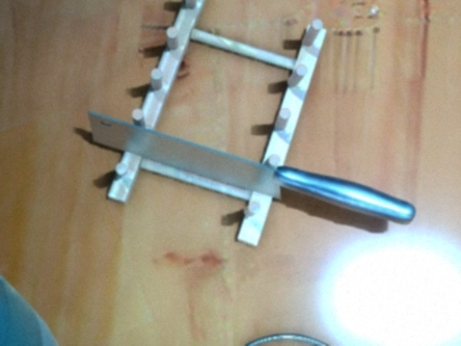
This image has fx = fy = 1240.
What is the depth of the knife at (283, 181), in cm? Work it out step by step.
True span ≈ 29.2 cm
Opposite edges: (91, 130), (414, 216)
Apparent span = √((414 - 91)² + (216 - 130)²) = 334 px
Depth = focal length × true span / apparent span = 1240 × 29.2 / 334 = 108.4 cm
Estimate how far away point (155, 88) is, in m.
1.122
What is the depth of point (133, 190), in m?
1.135
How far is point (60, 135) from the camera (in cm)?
113.8
